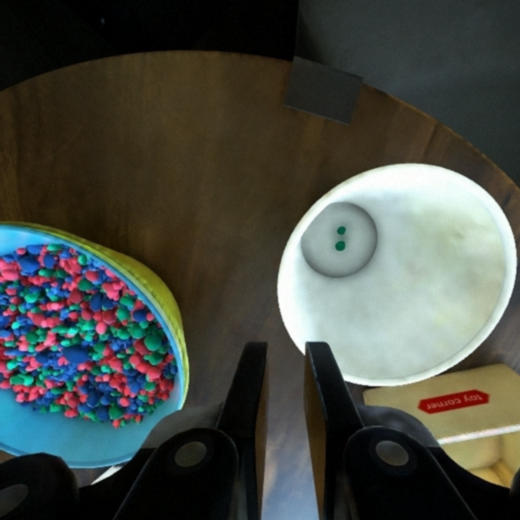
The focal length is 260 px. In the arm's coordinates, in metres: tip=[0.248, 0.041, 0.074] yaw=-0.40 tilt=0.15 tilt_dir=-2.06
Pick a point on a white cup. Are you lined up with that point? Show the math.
White cup: pixel (432, 229)
Spot straight below the gripper: (285, 260)
Gap right in the image ≈ 0.073 m
Gap up in the image ≈ 0.034 m
Image right, in the arm's axes = (cos(yaw), sin(yaw)) = (cos(-0.40), sin(-0.40)) = (0.921, -0.389)
Image up, in the arm's axes = (-sin(yaw), cos(yaw)) = (0.389, 0.921)
Move = gap right × image right + gap up × image up = 0.073 × (0.921, -0.389) + 0.034 × (0.389, 0.921) = (0.080, 0.003) m
Goal = tip + move = (0.248, 0.041) + (0.080, 0.003) = (0.328, 0.044) m
Length of the move = √(0.080² + 0.003²) = 0.080 m
Lined up (within 0.02 m)? 0.080 ≥ 0.02, so no
